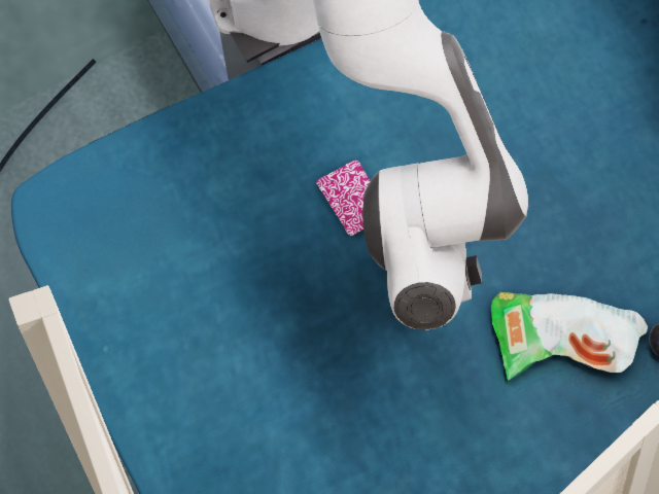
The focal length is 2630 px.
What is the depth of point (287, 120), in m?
3.372
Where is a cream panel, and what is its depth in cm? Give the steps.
Position in the image: (55, 350)
Endpoints: (53, 403), (90, 387)
Span in pixels = sqrt((90 - 53)**2 + (403 - 387)**2) = 40 px
Real span ~ 3.8 cm
Distance from the camera = focal length * real span / span in pixels = 2630 * 3.8 / 40 = 249.8 cm
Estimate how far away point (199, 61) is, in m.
3.926
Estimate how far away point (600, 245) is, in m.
3.298
